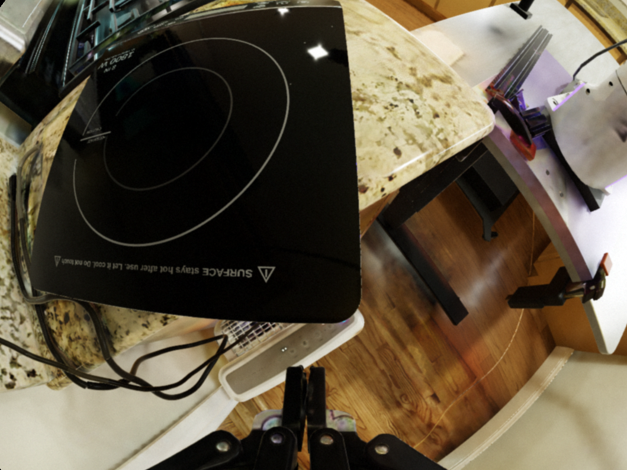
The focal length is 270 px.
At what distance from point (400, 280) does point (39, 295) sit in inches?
45.60

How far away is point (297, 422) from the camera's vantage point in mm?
84

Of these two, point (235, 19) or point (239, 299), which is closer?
point (239, 299)

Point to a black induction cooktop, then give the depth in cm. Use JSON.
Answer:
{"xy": [228, 137], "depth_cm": 17.0}

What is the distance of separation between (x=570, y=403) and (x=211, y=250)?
1449mm

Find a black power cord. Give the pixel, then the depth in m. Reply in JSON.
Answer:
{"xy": [73, 371], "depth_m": 0.168}

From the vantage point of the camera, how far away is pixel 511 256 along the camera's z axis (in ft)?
3.66

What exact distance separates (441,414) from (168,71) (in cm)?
143.5

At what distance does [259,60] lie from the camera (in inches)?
7.38

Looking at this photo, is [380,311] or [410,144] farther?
[380,311]

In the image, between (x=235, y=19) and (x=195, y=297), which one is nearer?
(x=195, y=297)

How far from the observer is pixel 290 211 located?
157 mm

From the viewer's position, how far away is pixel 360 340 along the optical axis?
1.06 meters

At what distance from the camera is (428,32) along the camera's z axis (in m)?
0.36

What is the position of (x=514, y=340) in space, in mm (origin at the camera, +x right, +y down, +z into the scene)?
(1006, 527, 1019)

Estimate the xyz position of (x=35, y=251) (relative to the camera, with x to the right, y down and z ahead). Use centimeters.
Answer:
(-25.5, 1.4, 15.4)

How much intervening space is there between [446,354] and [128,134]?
1.29 metres

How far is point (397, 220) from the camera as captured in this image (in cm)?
91.6

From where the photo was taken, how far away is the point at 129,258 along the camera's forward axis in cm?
15.2
